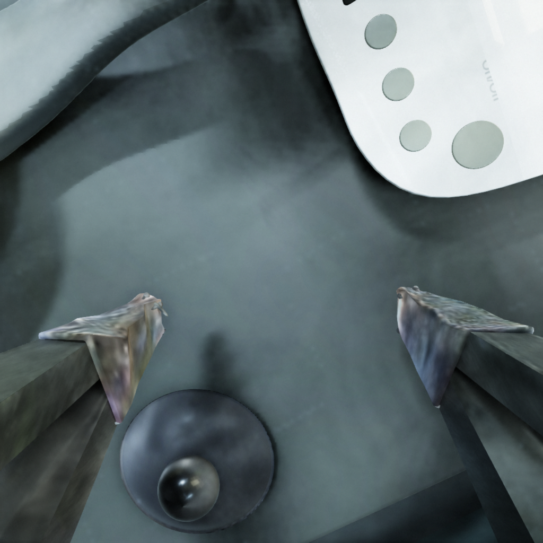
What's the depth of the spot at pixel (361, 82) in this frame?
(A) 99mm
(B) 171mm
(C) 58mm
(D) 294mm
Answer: A
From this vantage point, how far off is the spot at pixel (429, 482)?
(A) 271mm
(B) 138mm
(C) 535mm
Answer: B
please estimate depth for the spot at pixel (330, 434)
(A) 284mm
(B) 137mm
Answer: B
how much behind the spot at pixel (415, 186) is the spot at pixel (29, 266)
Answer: 28mm.
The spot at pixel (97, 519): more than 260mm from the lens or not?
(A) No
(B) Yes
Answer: A
